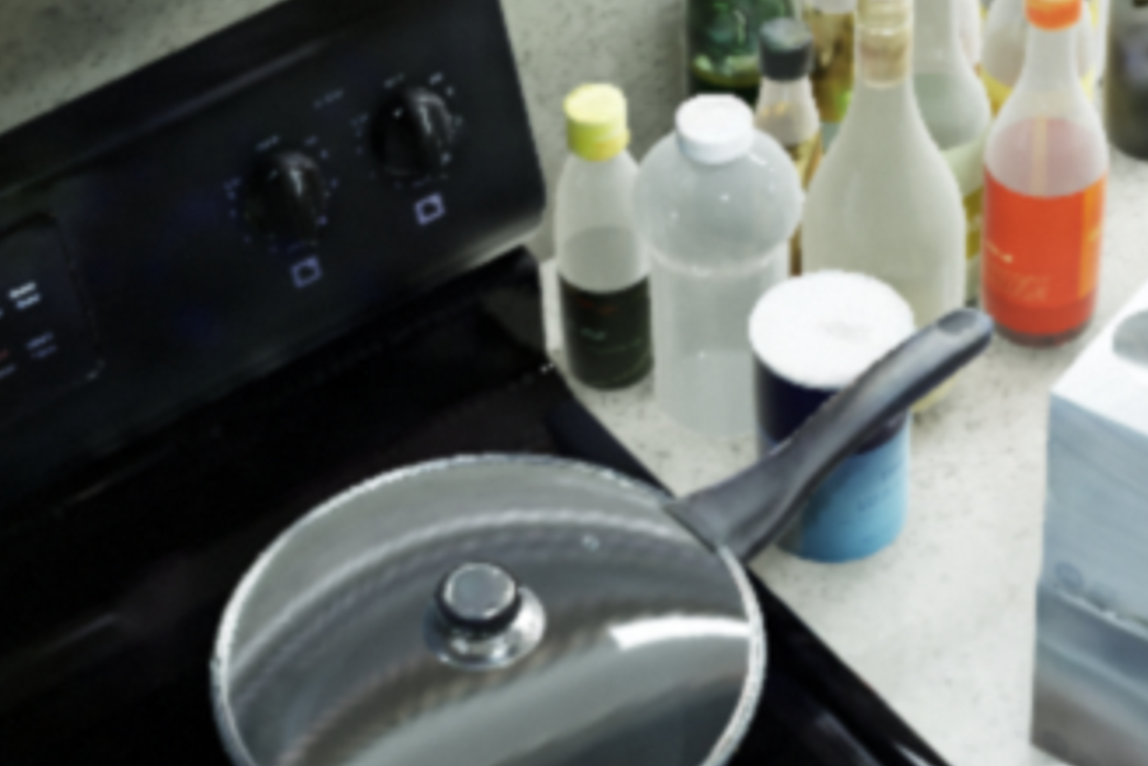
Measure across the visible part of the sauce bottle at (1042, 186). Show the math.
Actual span ≈ 6.6 cm
Edge pixels: (983, 184), (1105, 189)
Span in pixels = √((1105 − 983)² + (189 − 184)²) = 122 px
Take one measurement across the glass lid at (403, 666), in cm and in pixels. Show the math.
Actual span ≈ 27.0 cm
Edge pixels: (210, 666), (763, 666)
Span in pixels = 763 − 210 = 553 px
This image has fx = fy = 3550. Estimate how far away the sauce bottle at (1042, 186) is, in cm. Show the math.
Distance = focal length × actual span / span in pixels = 3550 × 6.6 / 122 = 192.0 cm
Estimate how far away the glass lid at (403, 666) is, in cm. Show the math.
Distance = focal length × actual span / span in pixels = 3550 × 27.0 / 553 = 173.3 cm
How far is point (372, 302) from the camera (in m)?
1.83
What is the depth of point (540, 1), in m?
1.98
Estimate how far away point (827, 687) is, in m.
1.78
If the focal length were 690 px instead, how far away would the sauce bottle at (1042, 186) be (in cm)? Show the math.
Distance = focal length × actual span / span in pixels = 690 × 6.6 / 122 = 37.3 cm
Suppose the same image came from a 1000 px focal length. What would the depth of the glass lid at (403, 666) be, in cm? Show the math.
Distance = focal length × actual span / span in pixels = 1000 × 27.0 / 553 = 48.8 cm
